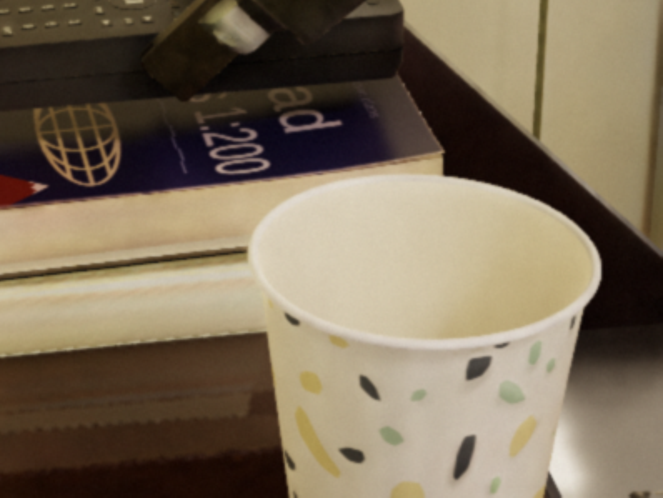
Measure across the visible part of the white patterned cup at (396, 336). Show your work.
Real size ≈ 7.7 cm
Endpoints: (268, 336), (578, 336)
Size in pixels = 578 − 268 = 310 px
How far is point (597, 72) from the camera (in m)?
1.70
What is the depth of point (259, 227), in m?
0.62
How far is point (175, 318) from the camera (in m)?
0.78
